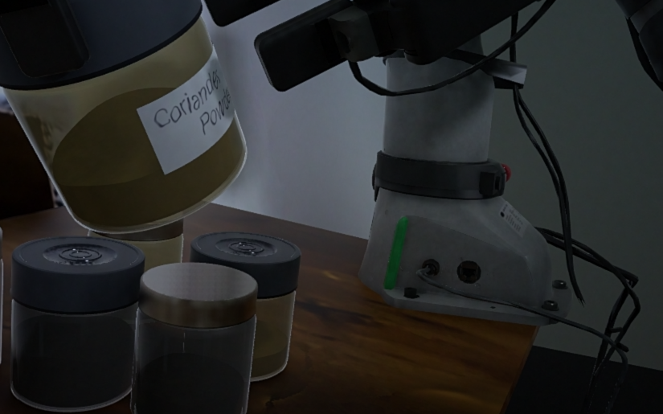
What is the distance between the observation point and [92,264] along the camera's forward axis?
440 millimetres

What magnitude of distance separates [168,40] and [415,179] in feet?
1.58

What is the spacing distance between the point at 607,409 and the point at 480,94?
1.072 ft

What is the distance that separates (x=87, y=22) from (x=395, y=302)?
513mm

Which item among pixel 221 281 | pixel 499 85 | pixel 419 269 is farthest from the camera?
pixel 499 85

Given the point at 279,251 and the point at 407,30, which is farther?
the point at 279,251

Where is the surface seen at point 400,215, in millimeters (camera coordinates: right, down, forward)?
(68, 8, 708)

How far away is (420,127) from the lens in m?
0.70

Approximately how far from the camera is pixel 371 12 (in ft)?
0.81

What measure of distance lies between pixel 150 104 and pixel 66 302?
21.8 centimetres

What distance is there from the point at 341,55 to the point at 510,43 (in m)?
0.31

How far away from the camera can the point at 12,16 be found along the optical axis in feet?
0.71

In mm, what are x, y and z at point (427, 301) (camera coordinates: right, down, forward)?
(92, 90, 693)

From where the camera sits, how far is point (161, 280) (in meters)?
0.43

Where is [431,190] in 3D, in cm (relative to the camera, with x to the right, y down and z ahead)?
(9.7, -1.6, 70.2)

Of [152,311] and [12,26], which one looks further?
[152,311]

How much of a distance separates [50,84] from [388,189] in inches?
20.27

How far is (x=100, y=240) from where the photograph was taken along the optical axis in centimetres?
48.9

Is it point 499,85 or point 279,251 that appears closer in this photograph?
point 279,251

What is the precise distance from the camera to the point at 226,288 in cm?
43.2

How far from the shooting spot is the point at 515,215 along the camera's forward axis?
72.7 cm

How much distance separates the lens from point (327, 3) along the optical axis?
0.850 feet

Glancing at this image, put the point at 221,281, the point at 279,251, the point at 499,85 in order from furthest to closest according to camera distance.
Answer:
the point at 499,85
the point at 279,251
the point at 221,281
